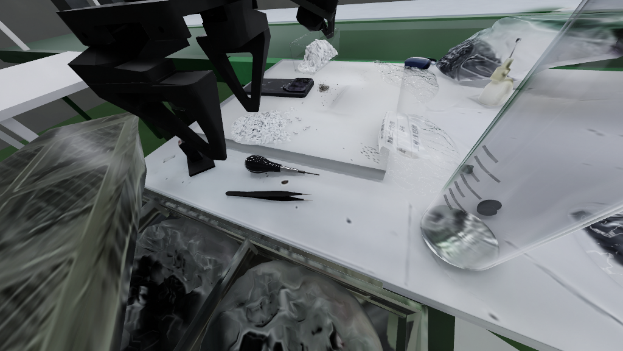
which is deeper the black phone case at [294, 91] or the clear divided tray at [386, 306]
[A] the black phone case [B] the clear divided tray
A
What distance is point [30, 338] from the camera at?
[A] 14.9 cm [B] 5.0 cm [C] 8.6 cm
C
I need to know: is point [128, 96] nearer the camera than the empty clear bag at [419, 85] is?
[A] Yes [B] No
A
